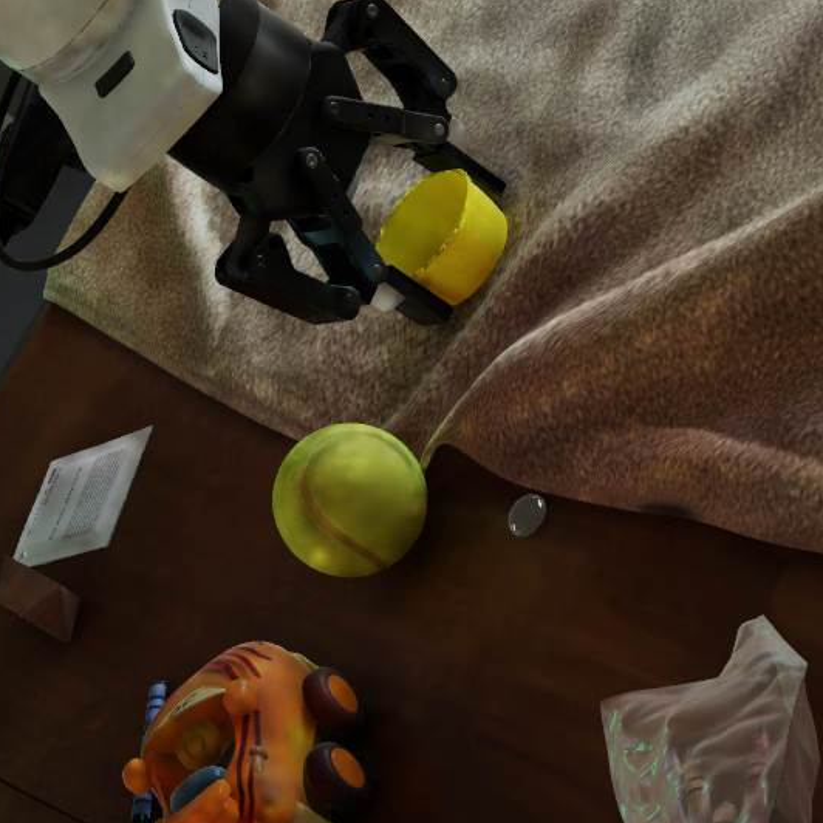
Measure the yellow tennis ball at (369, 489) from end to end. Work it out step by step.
Actual size ≈ 6.4 cm
Edge pixels: (280, 535), (418, 465)
Apparent size = √((418 − 280)² + (535 − 465)²) = 155 px
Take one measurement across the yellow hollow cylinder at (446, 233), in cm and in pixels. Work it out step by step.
Actual size ≈ 5.0 cm
Edge pixels: (415, 281), (477, 187)
Apparent size = √((477 − 415)² + (281 − 187)²) = 113 px
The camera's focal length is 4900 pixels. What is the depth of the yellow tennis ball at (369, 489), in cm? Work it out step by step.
Distance = focal length × actual size / apparent size = 4900 × 6.4 / 155 = 202.3 cm
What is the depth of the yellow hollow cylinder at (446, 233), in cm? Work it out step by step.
Distance = focal length × actual size / apparent size = 4900 × 5.0 / 113 = 216.8 cm
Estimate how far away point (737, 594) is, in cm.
184.9
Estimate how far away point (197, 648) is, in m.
2.150
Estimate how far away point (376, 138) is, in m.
2.090
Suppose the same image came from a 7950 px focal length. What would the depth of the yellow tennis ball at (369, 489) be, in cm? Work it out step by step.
Distance = focal length × actual size / apparent size = 7950 × 6.4 / 155 = 328.3 cm
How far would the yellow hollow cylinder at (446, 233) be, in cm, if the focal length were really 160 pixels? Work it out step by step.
Distance = focal length × actual size / apparent size = 160 × 5.0 / 113 = 7.1 cm
